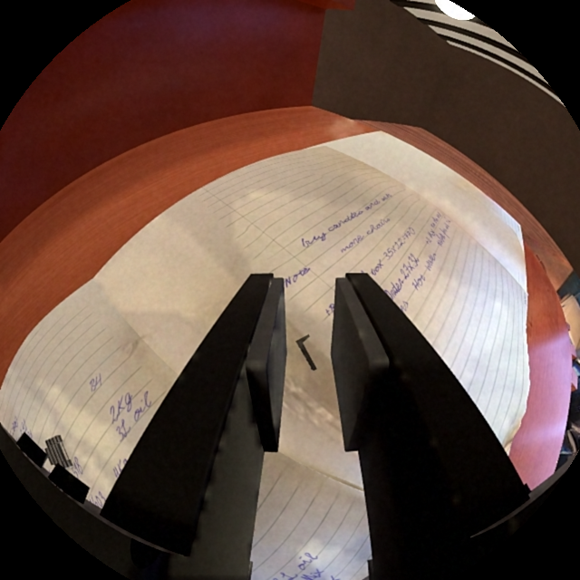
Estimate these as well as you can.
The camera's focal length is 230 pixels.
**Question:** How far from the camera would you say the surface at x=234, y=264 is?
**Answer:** I'd estimate 9.2 centimetres.

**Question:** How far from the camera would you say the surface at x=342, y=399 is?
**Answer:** I'd estimate 4.7 centimetres.

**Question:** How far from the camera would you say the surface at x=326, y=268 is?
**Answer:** I'd estimate 9.4 centimetres.

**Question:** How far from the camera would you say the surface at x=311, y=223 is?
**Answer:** I'd estimate 10.8 centimetres.

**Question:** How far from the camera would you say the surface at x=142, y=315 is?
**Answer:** I'd estimate 8.3 centimetres.

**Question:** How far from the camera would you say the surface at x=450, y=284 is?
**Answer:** I'd estimate 9.8 centimetres.

